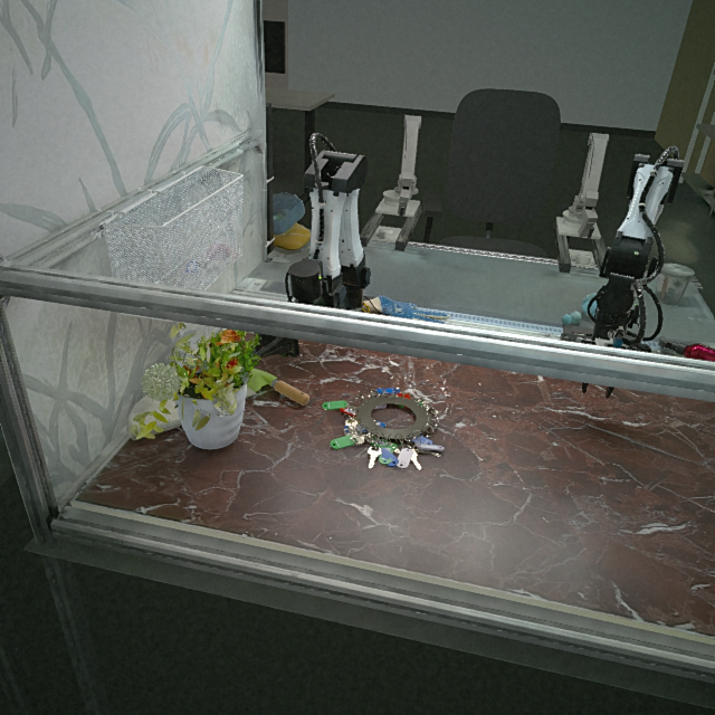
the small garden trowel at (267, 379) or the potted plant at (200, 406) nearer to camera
potted plant
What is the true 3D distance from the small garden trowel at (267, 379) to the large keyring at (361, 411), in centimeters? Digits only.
20.5
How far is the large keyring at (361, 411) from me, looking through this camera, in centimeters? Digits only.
118.3
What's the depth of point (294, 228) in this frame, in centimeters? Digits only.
198.0
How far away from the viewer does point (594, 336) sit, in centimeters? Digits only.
117.2
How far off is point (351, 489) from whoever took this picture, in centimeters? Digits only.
101.3
